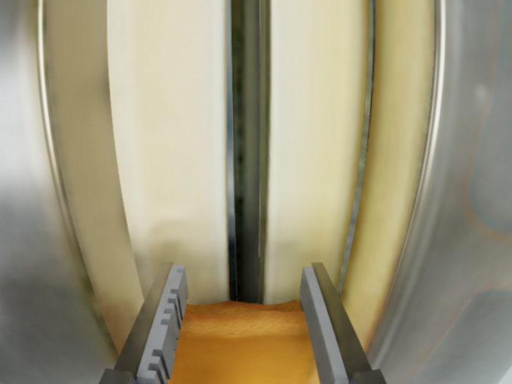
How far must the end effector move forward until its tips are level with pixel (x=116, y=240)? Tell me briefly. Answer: Pixel (x=116, y=240) is 13 mm ahead.
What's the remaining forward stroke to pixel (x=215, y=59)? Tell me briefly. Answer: 25 mm more.
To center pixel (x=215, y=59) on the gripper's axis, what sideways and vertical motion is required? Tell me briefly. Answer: Move 9 mm left and 67 mm up.
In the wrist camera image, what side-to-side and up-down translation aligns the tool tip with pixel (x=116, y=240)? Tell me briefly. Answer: Jog 46 mm left and 7 mm up.
